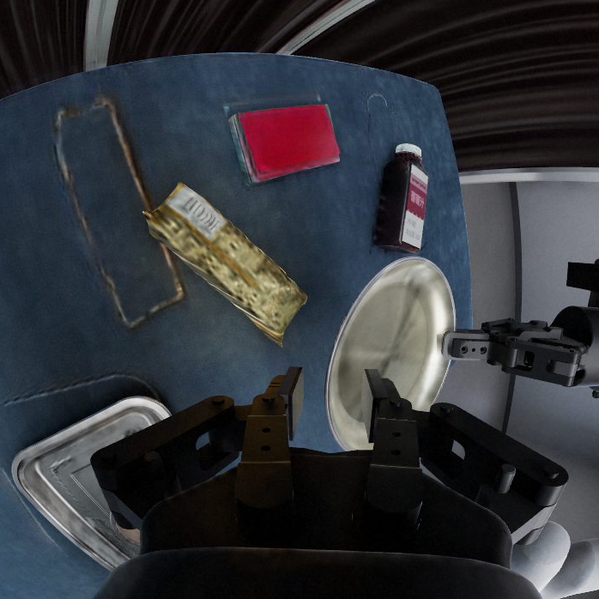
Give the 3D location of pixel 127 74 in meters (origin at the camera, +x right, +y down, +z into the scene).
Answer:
(-0.159, -0.203, 0.194)

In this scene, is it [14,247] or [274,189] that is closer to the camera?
[14,247]

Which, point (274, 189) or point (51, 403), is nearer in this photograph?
point (51, 403)

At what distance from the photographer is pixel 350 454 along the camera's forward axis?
0.258ft

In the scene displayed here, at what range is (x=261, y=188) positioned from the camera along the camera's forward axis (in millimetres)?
293

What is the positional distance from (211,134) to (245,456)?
27.8 centimetres

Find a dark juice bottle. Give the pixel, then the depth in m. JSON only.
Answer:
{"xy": [390, 226], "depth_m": 0.364}

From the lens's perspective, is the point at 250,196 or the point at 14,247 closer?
the point at 14,247

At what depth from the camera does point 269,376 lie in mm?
329

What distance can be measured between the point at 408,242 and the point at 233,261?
0.749 ft

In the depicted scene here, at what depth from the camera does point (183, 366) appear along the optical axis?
0.888 ft

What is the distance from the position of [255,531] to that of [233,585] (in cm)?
3.7

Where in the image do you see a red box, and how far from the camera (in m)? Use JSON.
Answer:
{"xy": [263, 158], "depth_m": 0.273}

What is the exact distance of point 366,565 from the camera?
20mm

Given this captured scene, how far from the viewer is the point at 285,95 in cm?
28.9

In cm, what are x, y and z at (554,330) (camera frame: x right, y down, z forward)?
(20.3, 2.4, 18.3)

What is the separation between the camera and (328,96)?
0.32 metres

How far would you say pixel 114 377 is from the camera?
233mm

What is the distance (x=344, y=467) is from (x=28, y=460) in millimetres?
285

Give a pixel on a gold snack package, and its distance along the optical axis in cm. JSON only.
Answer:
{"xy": [196, 226], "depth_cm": 22.0}
